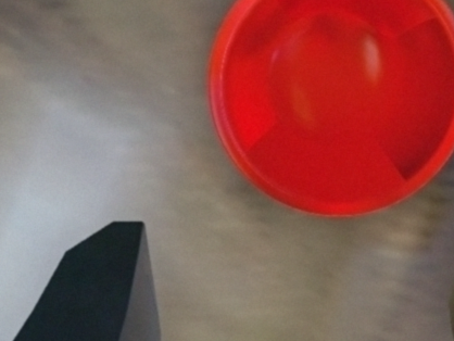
Would the gripper have to move left or right to meet the red bowl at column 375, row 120? Answer: Right.
Is the surface at column 113, row 25 found on the right side of the jaws from the camera's view? Answer: No.
How far does the hand need to go straight ahead to be even with the red bowl? Answer: About 1.6 inches.
Find the distance between the surface at column 113, row 25 and the camera. Answer: About 5.7 inches.
